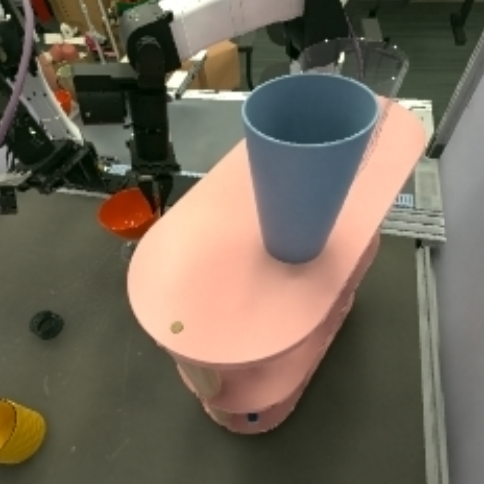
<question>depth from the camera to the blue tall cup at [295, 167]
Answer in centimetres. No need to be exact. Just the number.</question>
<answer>18</answer>
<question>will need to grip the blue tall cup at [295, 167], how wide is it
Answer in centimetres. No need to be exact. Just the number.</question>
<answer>7</answer>
